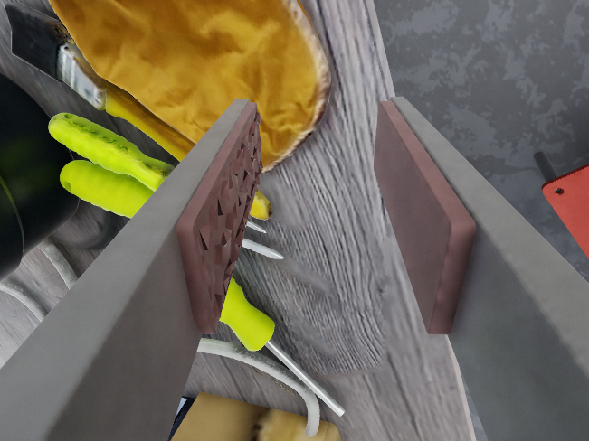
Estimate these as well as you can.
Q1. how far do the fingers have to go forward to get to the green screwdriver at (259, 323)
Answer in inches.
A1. To be level with the green screwdriver at (259, 323), the gripper must still advance 2.8 inches.

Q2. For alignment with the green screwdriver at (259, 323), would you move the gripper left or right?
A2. To center on the green screwdriver at (259, 323), the arm must translate left.

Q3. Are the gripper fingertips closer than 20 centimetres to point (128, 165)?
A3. Yes

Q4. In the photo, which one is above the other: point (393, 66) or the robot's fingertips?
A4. In the photo, point (393, 66) is above the robot's fingertips.

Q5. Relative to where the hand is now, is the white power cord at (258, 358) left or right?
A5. The white power cord at (258, 358) lies to the gripper's left.

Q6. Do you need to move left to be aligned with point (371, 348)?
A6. No

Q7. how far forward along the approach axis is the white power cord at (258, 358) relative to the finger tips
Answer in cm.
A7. Along the gripper's pointing direction, the white power cord at (258, 358) lies ahead of the fingertips by 7.5 centimetres.

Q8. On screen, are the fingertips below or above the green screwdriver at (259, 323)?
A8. In the photo, the fingertips are above the green screwdriver at (259, 323).

